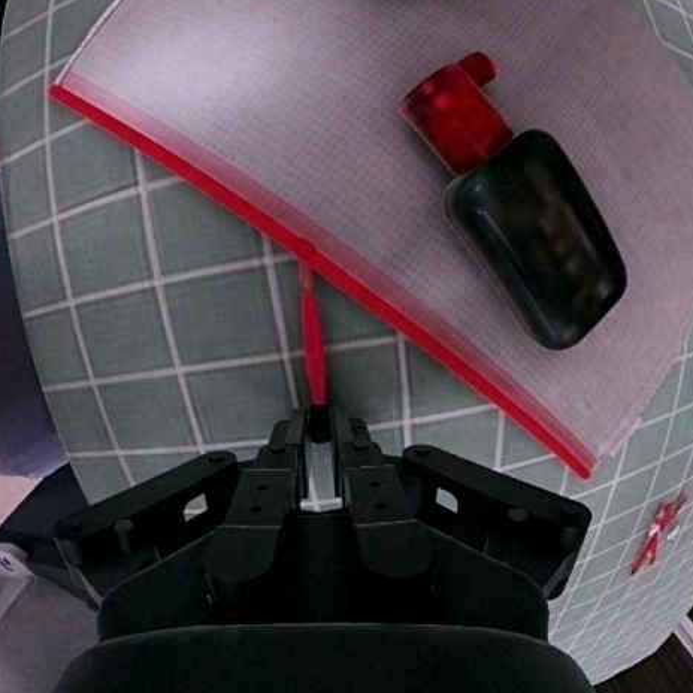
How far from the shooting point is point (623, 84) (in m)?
0.12

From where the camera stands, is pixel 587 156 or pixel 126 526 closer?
pixel 126 526

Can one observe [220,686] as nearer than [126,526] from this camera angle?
Yes

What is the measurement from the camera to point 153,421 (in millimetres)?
157

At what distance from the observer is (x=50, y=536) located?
8.22 inches

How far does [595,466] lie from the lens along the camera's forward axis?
18.0 centimetres

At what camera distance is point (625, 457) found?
189 millimetres

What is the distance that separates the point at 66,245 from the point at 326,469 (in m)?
0.16

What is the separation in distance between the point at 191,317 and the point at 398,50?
138 millimetres

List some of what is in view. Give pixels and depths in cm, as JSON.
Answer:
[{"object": "black bottle", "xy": [530, 238], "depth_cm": 11.3}]

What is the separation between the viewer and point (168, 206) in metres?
0.13

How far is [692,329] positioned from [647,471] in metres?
0.10

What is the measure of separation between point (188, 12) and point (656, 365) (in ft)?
0.95

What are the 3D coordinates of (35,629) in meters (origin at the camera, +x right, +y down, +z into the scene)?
(-0.198, 0.187, 0.135)

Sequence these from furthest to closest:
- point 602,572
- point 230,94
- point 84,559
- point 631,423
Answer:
1. point 602,572
2. point 631,423
3. point 230,94
4. point 84,559

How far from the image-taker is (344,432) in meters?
0.13

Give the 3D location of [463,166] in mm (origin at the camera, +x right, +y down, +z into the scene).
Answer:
(40, -59, 112)

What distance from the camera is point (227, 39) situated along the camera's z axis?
0.359ft
